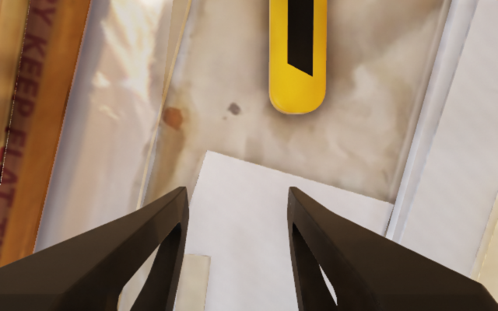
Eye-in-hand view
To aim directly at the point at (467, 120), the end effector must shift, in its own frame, up.
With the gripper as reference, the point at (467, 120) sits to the right.
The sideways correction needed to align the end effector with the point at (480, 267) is 122 millimeters to the right.
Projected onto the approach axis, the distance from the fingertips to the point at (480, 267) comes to 13 millimeters.
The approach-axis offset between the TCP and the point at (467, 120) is 44 millimeters.
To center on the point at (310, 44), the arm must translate right.
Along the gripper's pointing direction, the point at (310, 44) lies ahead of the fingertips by 51 millimeters.
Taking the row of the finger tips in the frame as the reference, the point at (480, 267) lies below it.
